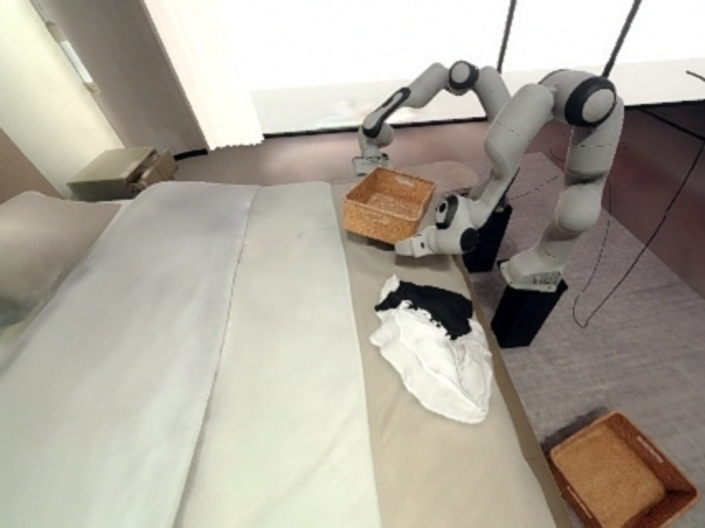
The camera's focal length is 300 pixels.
So how far away from us is the spot at (70, 212) in this picture in m? Answer in JSON.
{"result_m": 1.543}
How far is the white clothes at pixel (423, 344) from me, looking through this camera in m? Answer in JSON.
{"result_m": 0.844}
How far is the spot at (400, 357) from where the picture was taken in m? Answer in JSON.
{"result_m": 0.872}
Distance of the black clothes at pixel (453, 319) from the lens in m? Answer in JSON.
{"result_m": 0.933}
